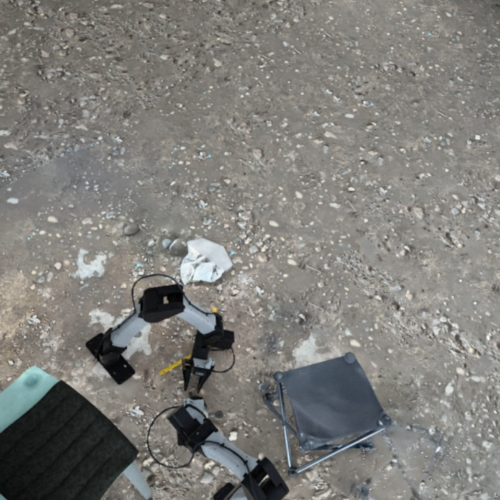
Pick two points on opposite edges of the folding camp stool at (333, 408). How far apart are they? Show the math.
Real size ≈ 31.1 cm
Endpoints: (282, 425), (376, 395)
Size in pixels = sqrt((376 - 282)^2 + (425 - 395)^2) = 99 px
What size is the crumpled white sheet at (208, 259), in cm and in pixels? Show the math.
Real size ≈ 17.9 cm
Endpoints: (182, 262), (229, 257)
Size in pixels = sqrt((229 - 182)^2 + (262 - 257)^2) = 47 px
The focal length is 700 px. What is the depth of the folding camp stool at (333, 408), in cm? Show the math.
Depth = focal length * real size / size in pixels = 700 * 31.1 / 99 = 219.9 cm
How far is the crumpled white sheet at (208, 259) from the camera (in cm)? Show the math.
Depth = focal length * real size / size in pixels = 700 * 17.9 / 47 = 266.6 cm
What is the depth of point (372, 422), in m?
2.18
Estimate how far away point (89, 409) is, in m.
1.97
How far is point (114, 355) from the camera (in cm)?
228.4
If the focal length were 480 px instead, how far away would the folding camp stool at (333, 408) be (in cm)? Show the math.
Depth = focal length * real size / size in pixels = 480 * 31.1 / 99 = 150.8 cm
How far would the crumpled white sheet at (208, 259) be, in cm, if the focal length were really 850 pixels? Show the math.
Depth = focal length * real size / size in pixels = 850 * 17.9 / 47 = 323.7 cm
